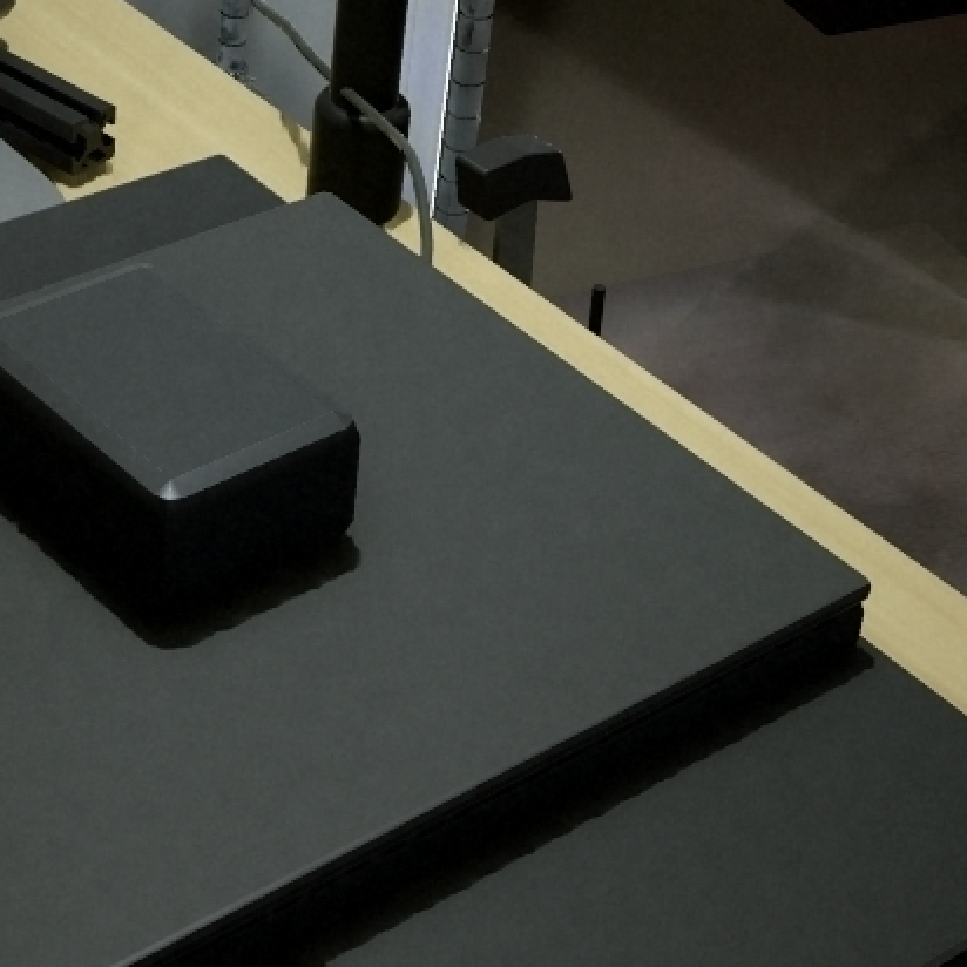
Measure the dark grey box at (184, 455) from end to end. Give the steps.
Physical size ≈ 11.1 cm
Endpoints: (16, 307), (301, 558)
Size in pixels = √((301 − 16)² + (558 − 307)²) = 380 px
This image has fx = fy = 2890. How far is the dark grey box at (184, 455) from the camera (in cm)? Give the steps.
Distance from the camera = focal length × physical size / size in pixels = 2890 × 11.1 / 380 = 84.4 cm
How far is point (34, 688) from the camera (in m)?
0.760
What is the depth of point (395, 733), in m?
0.758
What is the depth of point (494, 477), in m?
0.857
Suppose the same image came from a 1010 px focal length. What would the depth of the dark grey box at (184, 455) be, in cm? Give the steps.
Distance from the camera = focal length × physical size / size in pixels = 1010 × 11.1 / 380 = 29.5 cm
